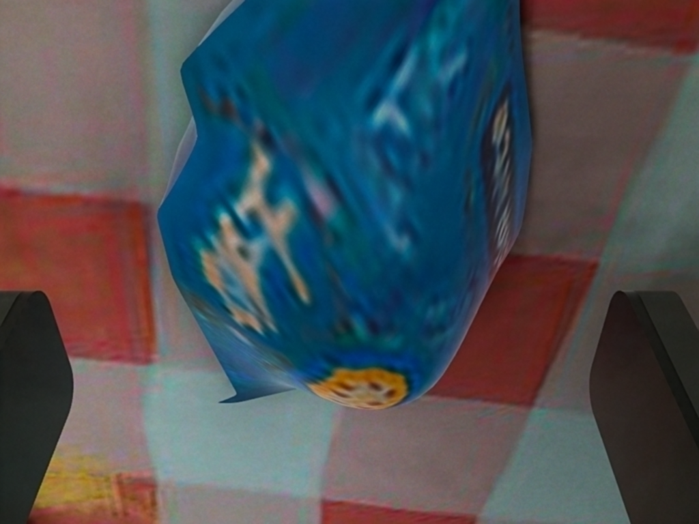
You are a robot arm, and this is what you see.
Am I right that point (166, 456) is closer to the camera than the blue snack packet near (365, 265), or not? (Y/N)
N.
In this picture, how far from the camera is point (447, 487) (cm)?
Approx. 18 cm.
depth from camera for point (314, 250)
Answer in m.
Approx. 0.10 m.
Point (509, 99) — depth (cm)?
Approx. 11 cm.
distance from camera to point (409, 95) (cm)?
Approx. 10 cm.
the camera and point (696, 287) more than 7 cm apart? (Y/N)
Y.
